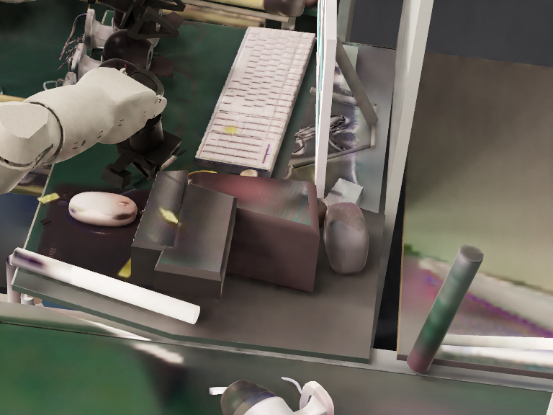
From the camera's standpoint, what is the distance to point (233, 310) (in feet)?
7.78

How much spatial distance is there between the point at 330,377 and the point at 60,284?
47.0cm

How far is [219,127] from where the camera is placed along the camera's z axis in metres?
2.69

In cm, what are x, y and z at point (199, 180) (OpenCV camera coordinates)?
(-12.6, -4.4, 237.8)

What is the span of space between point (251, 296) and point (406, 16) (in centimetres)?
63.3

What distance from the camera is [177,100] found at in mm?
2770

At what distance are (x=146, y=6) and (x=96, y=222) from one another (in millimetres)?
474

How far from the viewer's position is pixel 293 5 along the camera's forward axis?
2952 mm

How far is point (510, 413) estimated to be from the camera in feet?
7.46

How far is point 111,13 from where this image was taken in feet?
9.74

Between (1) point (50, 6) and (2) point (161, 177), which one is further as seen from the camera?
(1) point (50, 6)

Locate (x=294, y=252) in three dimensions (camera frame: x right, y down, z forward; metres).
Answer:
(0.029, 0.073, 2.348)

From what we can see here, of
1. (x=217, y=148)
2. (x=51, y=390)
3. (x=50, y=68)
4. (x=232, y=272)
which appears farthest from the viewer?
(x=50, y=68)

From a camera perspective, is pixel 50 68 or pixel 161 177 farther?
pixel 50 68

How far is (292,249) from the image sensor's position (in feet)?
7.69

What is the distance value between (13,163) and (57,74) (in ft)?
4.83

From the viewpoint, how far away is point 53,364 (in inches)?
89.72
